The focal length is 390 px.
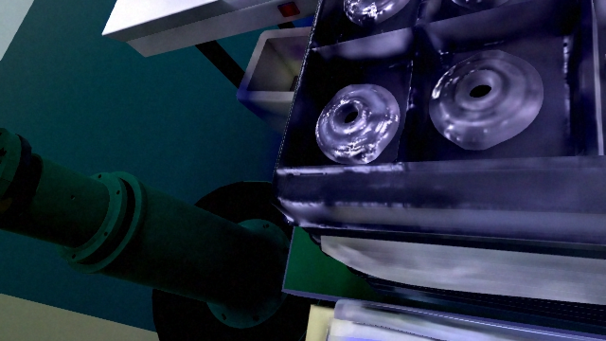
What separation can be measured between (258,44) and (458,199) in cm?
93.4

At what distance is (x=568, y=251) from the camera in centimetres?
13.8

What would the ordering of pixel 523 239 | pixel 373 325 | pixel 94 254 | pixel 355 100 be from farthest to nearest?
pixel 94 254, pixel 373 325, pixel 355 100, pixel 523 239

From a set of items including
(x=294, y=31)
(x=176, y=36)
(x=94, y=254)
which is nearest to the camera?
(x=94, y=254)

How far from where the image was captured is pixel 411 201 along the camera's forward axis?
0.139m

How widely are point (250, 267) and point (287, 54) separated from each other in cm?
55.6

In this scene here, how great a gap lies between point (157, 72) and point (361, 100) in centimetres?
196.2

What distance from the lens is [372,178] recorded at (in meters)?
0.152

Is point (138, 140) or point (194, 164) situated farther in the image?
point (138, 140)

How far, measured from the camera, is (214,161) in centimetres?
151.0

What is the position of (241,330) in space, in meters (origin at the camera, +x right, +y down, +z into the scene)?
(-0.135, 0.353, 0.868)

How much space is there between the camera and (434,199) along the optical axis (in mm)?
135

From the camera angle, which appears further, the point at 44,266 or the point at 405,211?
the point at 44,266

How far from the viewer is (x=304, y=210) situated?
0.170 meters

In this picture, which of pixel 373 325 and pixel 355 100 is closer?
pixel 355 100

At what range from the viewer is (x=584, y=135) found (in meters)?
0.117

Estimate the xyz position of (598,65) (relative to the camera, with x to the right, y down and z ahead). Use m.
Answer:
(0.103, -0.036, 0.136)

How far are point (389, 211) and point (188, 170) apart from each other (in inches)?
58.56

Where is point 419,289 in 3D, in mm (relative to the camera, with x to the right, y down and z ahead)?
(78, 79, 261)

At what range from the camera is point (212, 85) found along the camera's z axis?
1702 millimetres

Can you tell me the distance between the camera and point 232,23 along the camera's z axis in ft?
2.045

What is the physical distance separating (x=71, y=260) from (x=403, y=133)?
55.3cm

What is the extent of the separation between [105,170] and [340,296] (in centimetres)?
175.5
